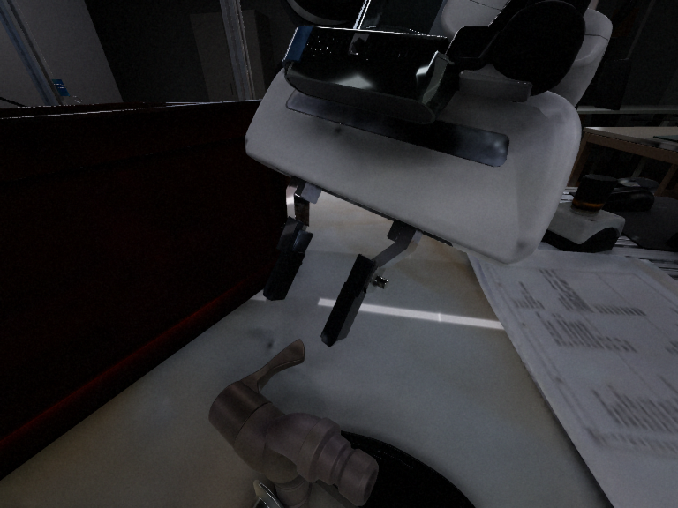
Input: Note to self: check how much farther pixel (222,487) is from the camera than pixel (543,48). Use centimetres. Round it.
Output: About 9 centimetres
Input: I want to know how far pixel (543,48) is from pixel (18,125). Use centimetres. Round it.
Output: About 24 centimetres
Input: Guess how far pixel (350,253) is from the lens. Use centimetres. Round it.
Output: About 40 centimetres
